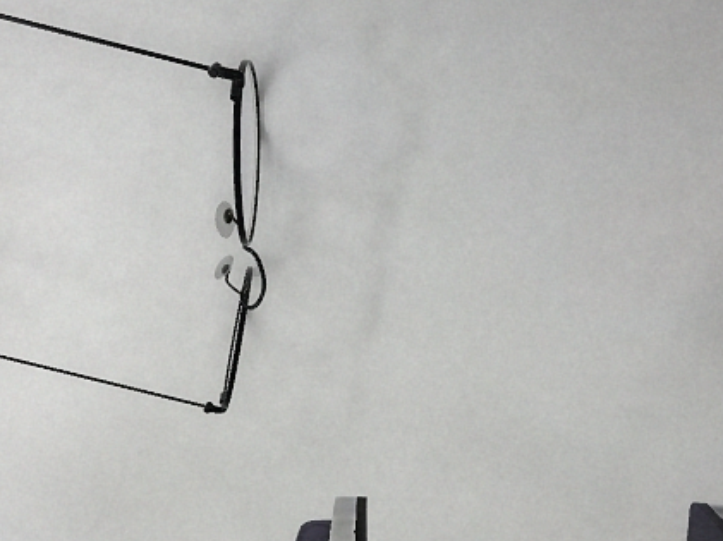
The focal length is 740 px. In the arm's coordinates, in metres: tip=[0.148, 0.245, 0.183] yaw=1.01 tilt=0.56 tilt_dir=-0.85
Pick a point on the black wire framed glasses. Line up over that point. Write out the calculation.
Black wire framed glasses: at (248, 90)
Spot straight below the gripper: (529, 278)
Offset right in the picture: about -0.078 m
Offset up in the picture: about 0.064 m
Picture right, in the arm's axes = (cos(yaw), sin(yaw)) = (cos(1.01), sin(1.01)) = (0.532, 0.847)
Picture up, in the arm's axes = (-sin(yaw), cos(yaw)) = (-0.847, 0.532)
Move = offset right * picture right + offset up * picture up = -0.078 * (0.532, 0.847) + 0.064 * (-0.847, 0.532) = (-0.096, -0.032) m
New position = tip + move = (0.148, 0.245) + (-0.096, -0.032) = (0.052, 0.213) m
Length of the move = sqrt((-0.096)^2 + (-0.032)^2) = 0.101 m
Lined up before the move (within 0.02 m)? 0.101 >= 0.02, so no
